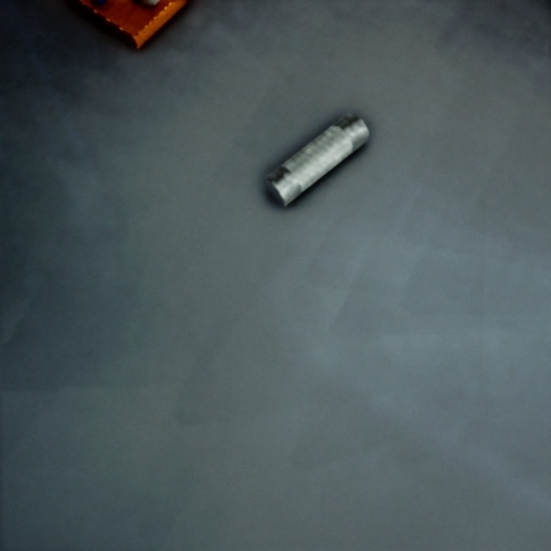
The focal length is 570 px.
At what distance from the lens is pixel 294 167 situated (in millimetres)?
241

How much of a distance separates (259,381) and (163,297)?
0.054 meters

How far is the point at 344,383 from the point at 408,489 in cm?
4.5

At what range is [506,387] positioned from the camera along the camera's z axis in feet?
0.727

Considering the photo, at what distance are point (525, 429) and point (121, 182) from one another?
199 millimetres

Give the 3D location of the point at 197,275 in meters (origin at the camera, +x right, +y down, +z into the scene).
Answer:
(-0.034, 0.000, 0.242)

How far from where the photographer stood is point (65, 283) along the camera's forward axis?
0.243m

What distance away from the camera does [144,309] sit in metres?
0.238

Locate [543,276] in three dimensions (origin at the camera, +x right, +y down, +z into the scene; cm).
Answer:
(11.2, 0.1, 23.6)

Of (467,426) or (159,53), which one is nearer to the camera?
(467,426)

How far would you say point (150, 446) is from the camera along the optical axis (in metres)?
0.219

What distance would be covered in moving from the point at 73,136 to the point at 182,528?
18.0cm

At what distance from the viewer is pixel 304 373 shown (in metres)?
0.226

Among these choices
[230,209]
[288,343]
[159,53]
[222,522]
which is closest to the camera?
[222,522]

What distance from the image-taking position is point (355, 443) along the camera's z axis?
0.217 meters

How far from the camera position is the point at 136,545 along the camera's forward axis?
8.18 inches

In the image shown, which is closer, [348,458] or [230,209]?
[348,458]
